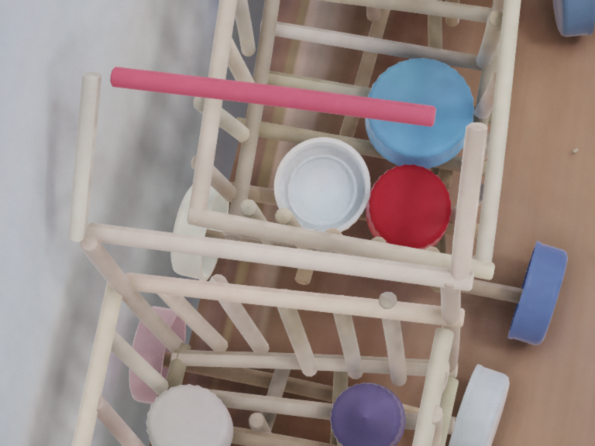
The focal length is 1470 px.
- does the cap located at column 379, row 423 sit further than 60 centimeters away from the lens
Return a boolean.
- false
- Range to the point at column 300, row 174?
- 45.8 centimeters
- How far off is the point at column 245, row 7 from whoever took this picture?
- 43.3 centimeters
- camera to the point at column 162, row 278 distance pls
- 39.0 centimeters
